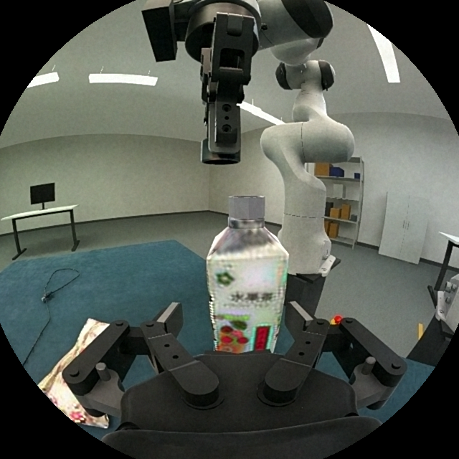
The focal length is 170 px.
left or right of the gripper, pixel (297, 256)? right
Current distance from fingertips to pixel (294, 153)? around 370 mm
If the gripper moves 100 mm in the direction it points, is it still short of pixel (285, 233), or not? yes
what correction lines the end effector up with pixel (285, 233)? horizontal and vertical right 135 mm, then up 67 mm
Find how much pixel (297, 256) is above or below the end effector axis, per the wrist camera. up 12 mm
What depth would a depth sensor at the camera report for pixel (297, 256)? around 383 mm
